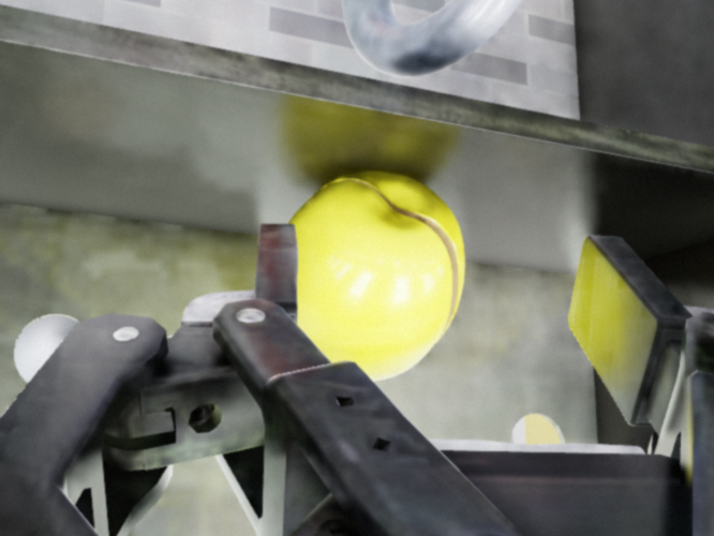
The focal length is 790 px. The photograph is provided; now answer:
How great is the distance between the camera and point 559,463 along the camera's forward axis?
0.097 metres

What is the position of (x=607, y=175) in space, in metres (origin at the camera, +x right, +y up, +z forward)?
(0.077, 0.029, 0.252)

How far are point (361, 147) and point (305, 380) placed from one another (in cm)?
14.2

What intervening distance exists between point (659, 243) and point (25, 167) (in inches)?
9.56

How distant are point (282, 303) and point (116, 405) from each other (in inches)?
1.40

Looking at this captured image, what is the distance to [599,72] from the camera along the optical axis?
393mm

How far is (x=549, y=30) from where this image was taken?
0.408 meters

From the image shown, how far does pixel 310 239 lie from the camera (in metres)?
0.238

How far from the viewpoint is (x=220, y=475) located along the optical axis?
0.292 m

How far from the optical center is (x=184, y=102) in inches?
7.89

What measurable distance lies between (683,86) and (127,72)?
0.250 meters

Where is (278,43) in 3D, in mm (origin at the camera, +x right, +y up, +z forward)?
(-35, 99, 342)

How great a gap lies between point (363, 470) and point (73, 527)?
30 millimetres

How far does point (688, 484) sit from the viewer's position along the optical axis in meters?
0.087

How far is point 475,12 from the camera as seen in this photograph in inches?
9.41

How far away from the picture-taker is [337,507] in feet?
0.286

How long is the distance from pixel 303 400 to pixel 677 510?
0.143 feet

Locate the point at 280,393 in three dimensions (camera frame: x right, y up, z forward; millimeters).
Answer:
(-10, -15, 96)
